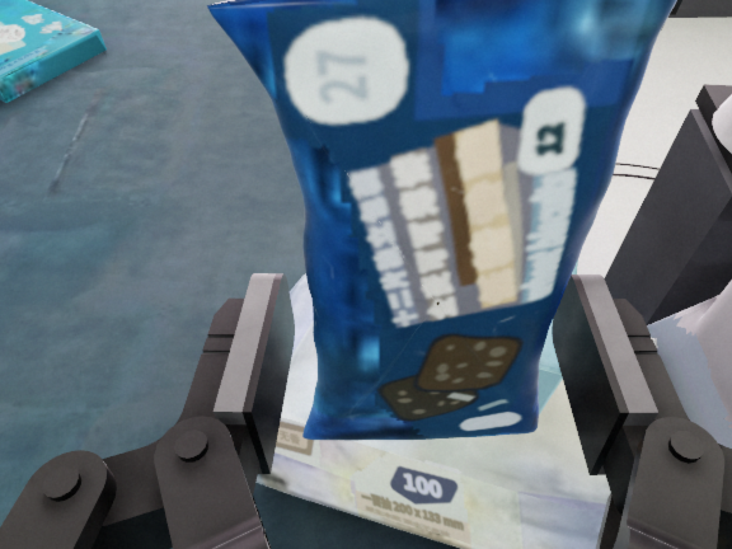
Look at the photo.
Judging by eye, pixel (113, 519) is 9 cm from the camera.
Judging by eye, pixel (589, 187) is 9 cm from the camera.
Judging by eye, pixel (268, 531) is 34 cm from the camera.
Judging by eye, pixel (432, 536) is 31 cm from the camera.
Judging by eye, pixel (642, 334) is 11 cm from the camera.
